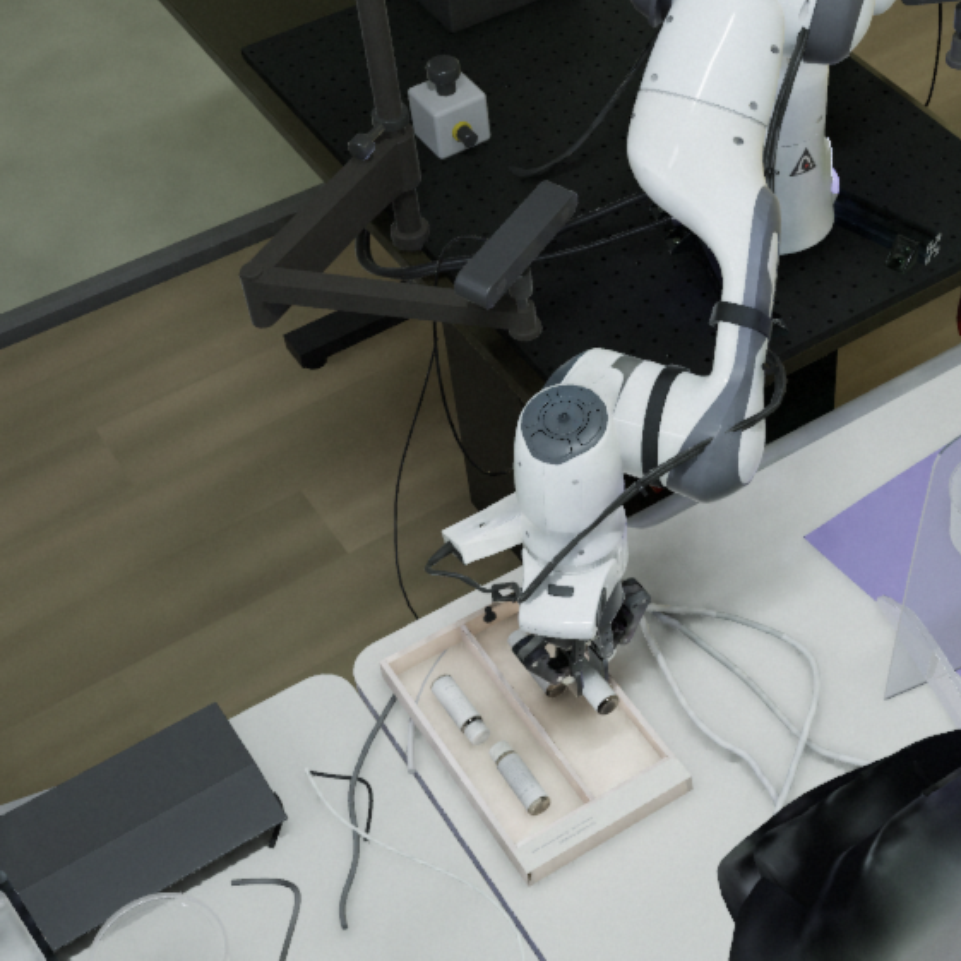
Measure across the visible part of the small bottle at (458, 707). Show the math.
Physical size: about 8.0 cm
Opposite edges: (436, 677), (483, 741)
Size in pixels = sqrt((483 - 436)^2 + (741 - 677)^2) = 79 px
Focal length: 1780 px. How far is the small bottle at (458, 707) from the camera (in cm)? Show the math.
Depth = focal length * physical size / size in pixels = 1780 * 8.0 / 79 = 180.3 cm
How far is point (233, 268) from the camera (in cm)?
328.1
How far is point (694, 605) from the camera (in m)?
1.815
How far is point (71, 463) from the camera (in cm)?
296.1
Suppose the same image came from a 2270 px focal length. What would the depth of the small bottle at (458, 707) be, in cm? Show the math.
Depth = focal length * physical size / size in pixels = 2270 * 8.0 / 79 = 229.9 cm
